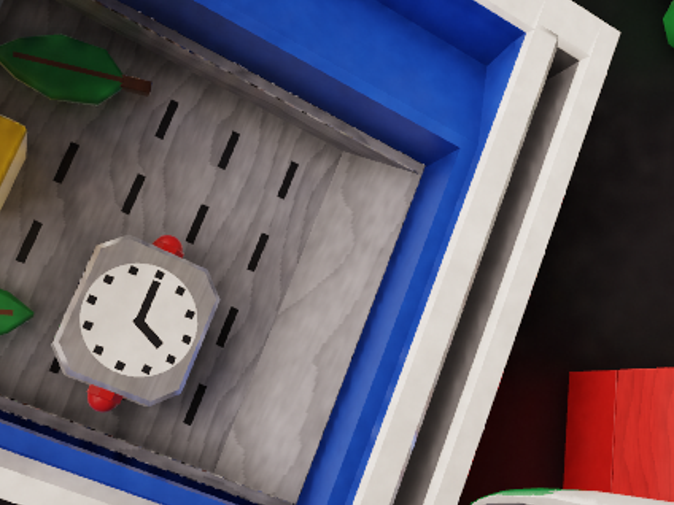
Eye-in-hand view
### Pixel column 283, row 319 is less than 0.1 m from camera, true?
No.

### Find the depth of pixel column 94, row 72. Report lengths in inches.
Roughly 8.6 in from the viewpoint.

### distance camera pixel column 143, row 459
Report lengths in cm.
Maybe 20.2 cm.

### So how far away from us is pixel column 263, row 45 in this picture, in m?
About 0.214 m.

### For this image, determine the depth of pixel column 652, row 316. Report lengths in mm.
The camera is 285 mm from pixel column 652, row 316.

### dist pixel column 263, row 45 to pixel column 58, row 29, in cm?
That's roughly 4.8 cm.

